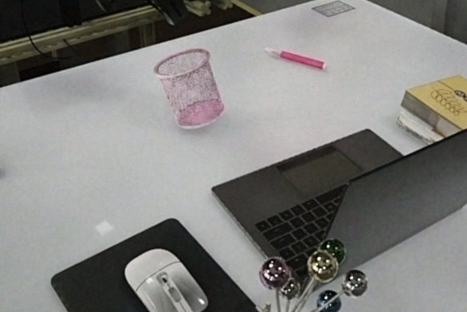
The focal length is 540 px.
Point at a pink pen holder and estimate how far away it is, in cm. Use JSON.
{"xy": [202, 114], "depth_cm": 85.2}
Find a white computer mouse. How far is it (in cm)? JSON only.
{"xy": [162, 289], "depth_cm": 56.2}
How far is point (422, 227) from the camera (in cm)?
69.8
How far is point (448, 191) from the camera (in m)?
0.657
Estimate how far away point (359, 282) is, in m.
0.442
